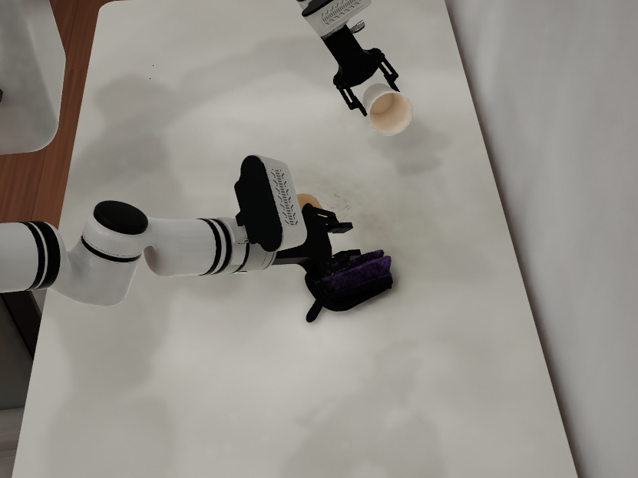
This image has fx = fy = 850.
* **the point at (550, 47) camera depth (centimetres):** 111
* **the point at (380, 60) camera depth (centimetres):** 133
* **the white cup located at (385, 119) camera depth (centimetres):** 137
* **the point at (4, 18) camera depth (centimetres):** 93
